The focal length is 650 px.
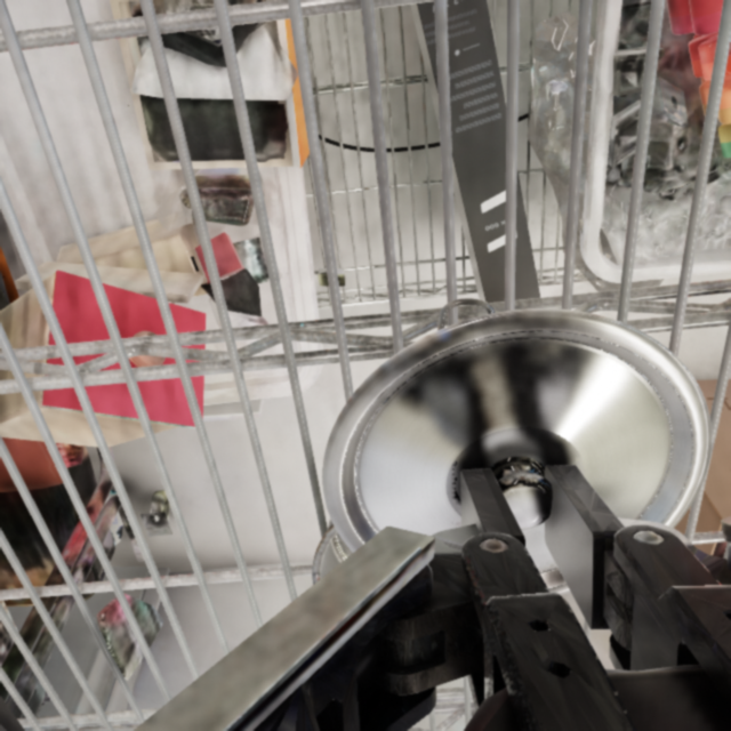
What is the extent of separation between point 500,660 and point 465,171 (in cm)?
63.4

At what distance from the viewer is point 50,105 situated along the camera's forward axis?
584 mm

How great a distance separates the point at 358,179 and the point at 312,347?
320mm

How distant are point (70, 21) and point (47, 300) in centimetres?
44.1

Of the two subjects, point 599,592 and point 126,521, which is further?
point 126,521

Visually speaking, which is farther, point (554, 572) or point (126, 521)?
point (126, 521)

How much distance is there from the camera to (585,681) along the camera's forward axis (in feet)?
0.259

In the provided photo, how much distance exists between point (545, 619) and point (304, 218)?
579mm

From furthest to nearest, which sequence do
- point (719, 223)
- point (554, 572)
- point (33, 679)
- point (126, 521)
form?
point (126, 521)
point (33, 679)
point (719, 223)
point (554, 572)

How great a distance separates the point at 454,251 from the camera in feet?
0.713

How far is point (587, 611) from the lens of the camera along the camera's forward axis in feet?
0.440

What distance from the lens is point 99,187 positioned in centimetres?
62.5

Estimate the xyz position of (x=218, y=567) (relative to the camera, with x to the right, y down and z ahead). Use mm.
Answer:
(-300, 412, 1335)

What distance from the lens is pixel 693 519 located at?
11.13 inches

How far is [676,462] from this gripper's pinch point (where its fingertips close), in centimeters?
4.3

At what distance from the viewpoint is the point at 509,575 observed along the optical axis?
0.361ft

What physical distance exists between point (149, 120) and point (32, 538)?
759mm

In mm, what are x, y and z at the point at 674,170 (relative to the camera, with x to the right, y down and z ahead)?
(319, -201, 675)

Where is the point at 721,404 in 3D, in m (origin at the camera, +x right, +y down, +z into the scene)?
(0.137, 0.015, 0.251)

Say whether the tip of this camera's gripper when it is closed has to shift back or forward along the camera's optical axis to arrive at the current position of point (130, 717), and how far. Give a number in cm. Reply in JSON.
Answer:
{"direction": "forward", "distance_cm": 19.6}

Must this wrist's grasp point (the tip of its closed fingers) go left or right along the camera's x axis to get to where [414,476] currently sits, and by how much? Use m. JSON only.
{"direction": "left", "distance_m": 0.026}

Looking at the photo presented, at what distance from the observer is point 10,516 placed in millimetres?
994

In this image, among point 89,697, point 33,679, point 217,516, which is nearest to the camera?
point 89,697

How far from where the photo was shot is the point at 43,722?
36.4 cm

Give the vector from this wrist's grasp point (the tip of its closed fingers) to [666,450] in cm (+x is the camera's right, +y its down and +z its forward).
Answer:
(3.8, -1.4, 0.1)

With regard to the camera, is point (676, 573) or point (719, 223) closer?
point (676, 573)

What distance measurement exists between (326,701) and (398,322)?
153 millimetres
